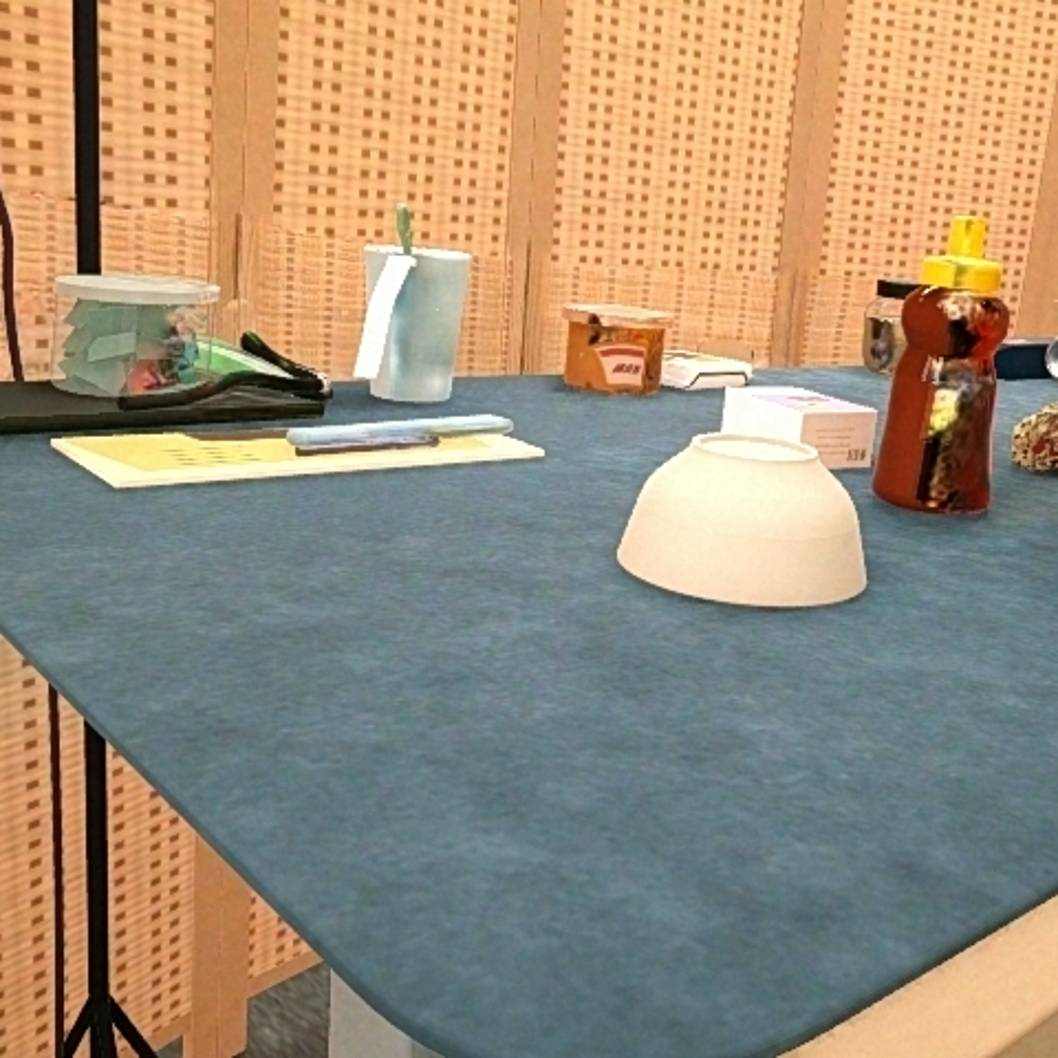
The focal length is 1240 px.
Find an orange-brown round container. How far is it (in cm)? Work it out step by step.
Pixel: (616, 364)
Edges: (566, 354), (660, 363)
Size in the image = √((660 − 566)² + (363 − 354)²) = 94 px
Actual size ≈ 7.8 cm
Distance = focal length × actual size ÷ size in the image = 1240 × 7.8 ÷ 94 = 102.9 cm
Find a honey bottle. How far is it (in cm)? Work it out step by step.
Pixel: (957, 397)
Edges: (927, 513), (952, 288)
Size in the image = √((952 − 927)² + (513 − 288)²) = 226 px
Actual size ≈ 12.4 cm
Distance = focal length × actual size ÷ size in the image = 1240 × 12.4 ÷ 226 = 68.0 cm
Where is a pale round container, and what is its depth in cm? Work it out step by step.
Pixel: (807, 525)
Edges: (628, 520), (856, 520)
Size in the image = 856 − 628 = 228 px
Actual size ≈ 9.9 cm
Distance = focal length × actual size ÷ size in the image = 1240 × 9.9 ÷ 228 = 53.8 cm
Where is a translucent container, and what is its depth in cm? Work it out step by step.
Pixel: (411, 360)
Edges: (406, 400), (417, 249)
Size in the image = √((417 − 406)² + (400 − 249)²) = 151 px
Actual size ≈ 10.8 cm
Distance = focal length × actual size ÷ size in the image = 1240 × 10.8 ÷ 151 = 88.7 cm
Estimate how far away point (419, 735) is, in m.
0.37
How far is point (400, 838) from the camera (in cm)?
30.9
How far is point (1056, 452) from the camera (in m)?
0.84
